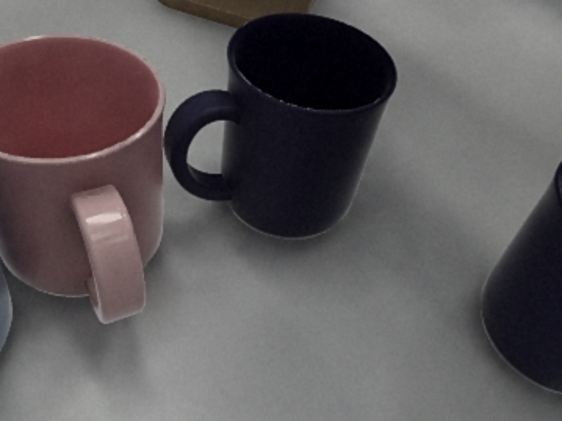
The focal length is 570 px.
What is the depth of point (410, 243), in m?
0.327
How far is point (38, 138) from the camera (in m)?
0.277
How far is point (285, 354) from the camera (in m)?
0.267
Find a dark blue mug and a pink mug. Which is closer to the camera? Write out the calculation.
Dark blue mug: pixel (331, 94), depth ≈ 32.2 cm
Pink mug: pixel (46, 141), depth ≈ 28.2 cm
Depths: 28.2 < 32.2
Closer to the camera: pink mug
